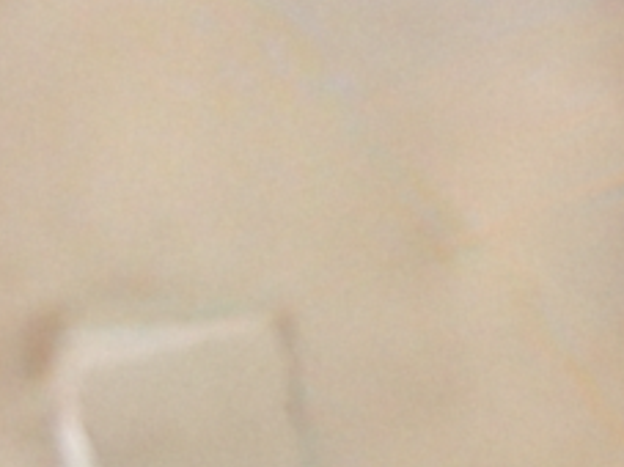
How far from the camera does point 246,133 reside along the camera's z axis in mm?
150

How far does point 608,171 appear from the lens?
0.152m

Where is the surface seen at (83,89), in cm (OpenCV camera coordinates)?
(-3.0, -1.9, 15.0)

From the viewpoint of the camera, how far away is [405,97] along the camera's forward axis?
15.2cm

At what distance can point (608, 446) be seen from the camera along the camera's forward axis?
151mm

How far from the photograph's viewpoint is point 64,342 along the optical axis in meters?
0.148

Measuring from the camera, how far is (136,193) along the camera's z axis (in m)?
0.149

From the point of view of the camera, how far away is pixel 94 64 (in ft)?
0.492

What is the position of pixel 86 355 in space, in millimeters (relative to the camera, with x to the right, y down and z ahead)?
(-30, 16, 148)

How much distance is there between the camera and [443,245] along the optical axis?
151 millimetres

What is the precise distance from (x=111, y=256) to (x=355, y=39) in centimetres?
4.3

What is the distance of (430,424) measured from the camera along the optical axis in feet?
0.491

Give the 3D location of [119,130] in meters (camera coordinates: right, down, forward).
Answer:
(-0.025, -0.014, 0.150)
